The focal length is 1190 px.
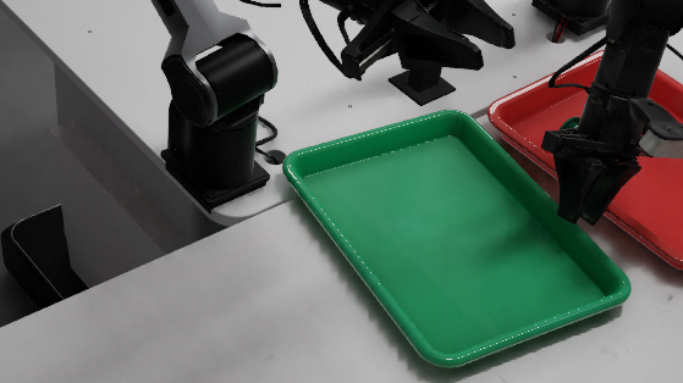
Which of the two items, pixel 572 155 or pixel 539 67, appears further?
pixel 539 67

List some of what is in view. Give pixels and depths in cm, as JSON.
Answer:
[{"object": "green tray", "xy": [436, 210], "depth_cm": 126.9}]

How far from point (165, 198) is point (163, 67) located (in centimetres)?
50.2

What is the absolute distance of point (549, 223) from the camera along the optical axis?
4.129 feet

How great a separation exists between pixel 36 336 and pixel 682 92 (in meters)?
0.811

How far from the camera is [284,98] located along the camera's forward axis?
1.393m

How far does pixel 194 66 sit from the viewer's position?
1.140 m

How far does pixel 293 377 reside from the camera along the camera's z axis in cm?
108.1

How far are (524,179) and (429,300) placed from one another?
0.661ft

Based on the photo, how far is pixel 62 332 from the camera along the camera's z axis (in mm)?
1092

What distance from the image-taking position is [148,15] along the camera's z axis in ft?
4.882

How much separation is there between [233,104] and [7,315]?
1.062 meters

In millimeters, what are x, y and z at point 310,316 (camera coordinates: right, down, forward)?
(-29, 120, 1139)

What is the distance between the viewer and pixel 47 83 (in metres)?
2.557

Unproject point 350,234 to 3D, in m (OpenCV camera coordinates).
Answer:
(0.009, 0.045, 1.226)

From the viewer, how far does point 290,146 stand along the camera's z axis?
1.328 m

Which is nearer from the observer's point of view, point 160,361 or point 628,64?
point 160,361

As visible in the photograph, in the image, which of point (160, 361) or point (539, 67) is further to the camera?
point (539, 67)
